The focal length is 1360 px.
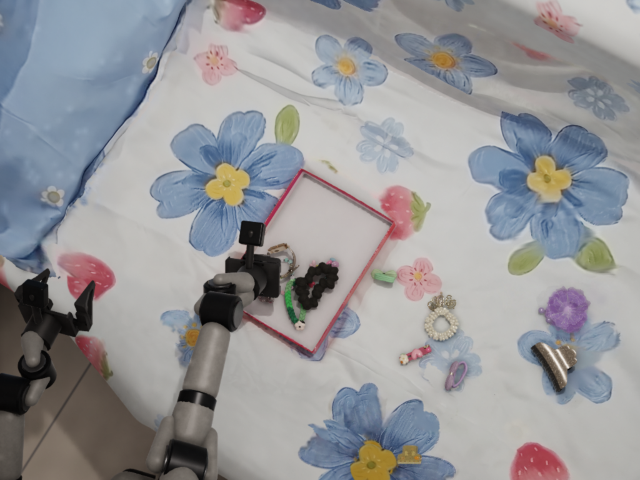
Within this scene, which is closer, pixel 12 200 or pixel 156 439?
pixel 156 439

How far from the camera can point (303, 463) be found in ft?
8.069

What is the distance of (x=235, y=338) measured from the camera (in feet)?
8.294

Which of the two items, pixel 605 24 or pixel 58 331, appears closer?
pixel 605 24

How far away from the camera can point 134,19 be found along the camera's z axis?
256.5cm

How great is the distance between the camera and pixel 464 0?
2184 mm

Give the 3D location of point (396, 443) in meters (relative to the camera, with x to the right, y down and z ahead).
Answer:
(0.137, 0.364, 2.440)

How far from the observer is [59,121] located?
101.63 inches

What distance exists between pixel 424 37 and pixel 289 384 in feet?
2.211

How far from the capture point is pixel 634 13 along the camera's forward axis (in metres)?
2.027

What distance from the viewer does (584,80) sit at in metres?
2.299

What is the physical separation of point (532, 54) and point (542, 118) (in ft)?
0.618

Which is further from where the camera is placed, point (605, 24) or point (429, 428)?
point (429, 428)

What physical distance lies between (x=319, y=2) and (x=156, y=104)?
433 mm

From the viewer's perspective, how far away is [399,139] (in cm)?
256.3

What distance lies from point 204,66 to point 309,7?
0.268m

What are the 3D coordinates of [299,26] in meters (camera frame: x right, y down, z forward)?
(-0.040, -0.404, 2.581)
